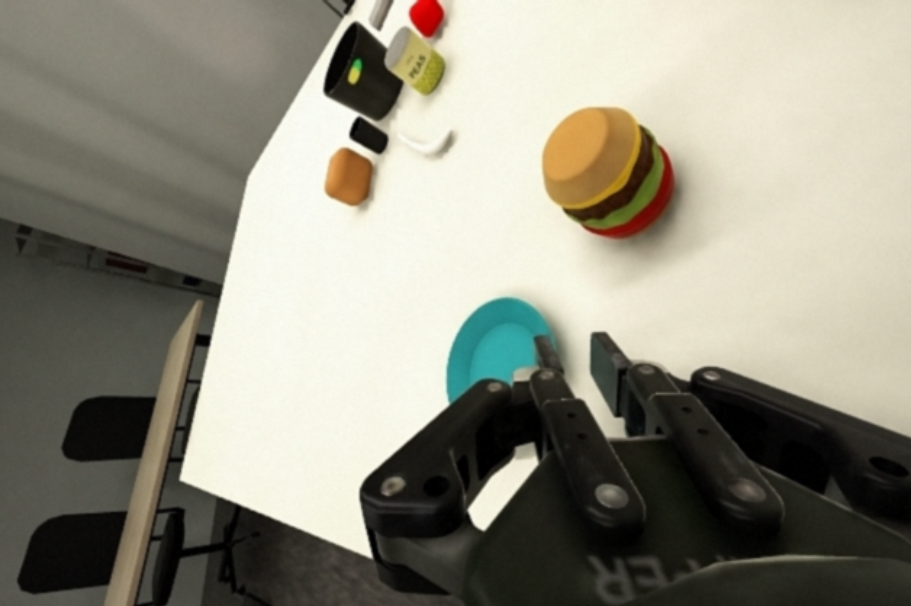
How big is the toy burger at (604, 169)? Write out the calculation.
Physical size ≈ 6.9 cm
Endpoints: (558, 123), (656, 221)
Size in pixels = √((656 − 558)² + (221 − 123)²) = 139 px
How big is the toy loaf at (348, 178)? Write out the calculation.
Physical size ≈ 6.4 cm
Endpoints: (344, 202), (354, 150)
Size in pixels = √((354 − 344)² + (202 − 150)²) = 53 px
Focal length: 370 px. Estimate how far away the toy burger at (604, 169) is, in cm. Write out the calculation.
Depth = focal length × physical size / size in pixels = 370 × 6.9 / 139 = 18.4 cm
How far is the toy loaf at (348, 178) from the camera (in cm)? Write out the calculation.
Depth = focal length × physical size / size in pixels = 370 × 6.4 / 53 = 44.7 cm
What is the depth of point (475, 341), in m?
0.269
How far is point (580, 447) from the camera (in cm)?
8.5
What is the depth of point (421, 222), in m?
0.371
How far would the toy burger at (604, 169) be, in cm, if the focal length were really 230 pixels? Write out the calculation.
Depth = focal length × physical size / size in pixels = 230 × 6.9 / 139 = 11.4 cm
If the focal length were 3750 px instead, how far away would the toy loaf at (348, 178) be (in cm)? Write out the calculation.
Depth = focal length × physical size / size in pixels = 3750 × 6.4 / 53 = 452.8 cm
